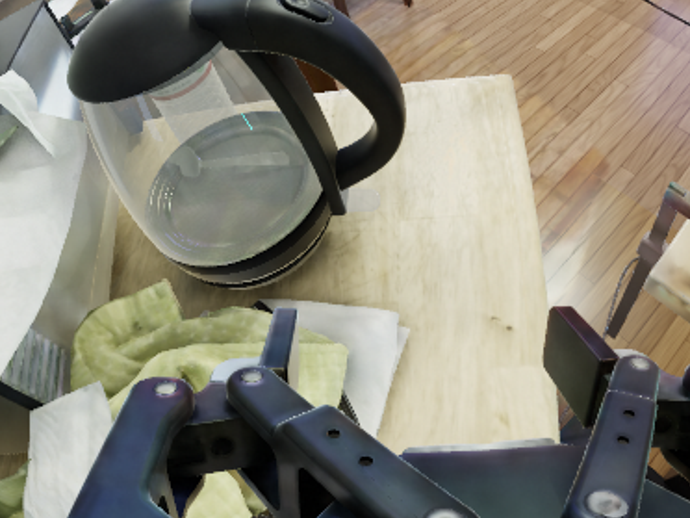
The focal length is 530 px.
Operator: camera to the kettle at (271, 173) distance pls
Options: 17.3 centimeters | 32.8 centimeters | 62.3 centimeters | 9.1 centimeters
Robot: 32.8 centimeters
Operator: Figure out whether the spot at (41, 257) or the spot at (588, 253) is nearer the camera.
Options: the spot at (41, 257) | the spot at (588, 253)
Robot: the spot at (41, 257)
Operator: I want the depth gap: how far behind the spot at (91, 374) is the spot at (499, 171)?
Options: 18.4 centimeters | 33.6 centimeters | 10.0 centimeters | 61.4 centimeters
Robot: 10.0 centimeters
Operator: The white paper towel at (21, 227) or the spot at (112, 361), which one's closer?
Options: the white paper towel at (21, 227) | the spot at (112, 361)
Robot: the white paper towel at (21, 227)
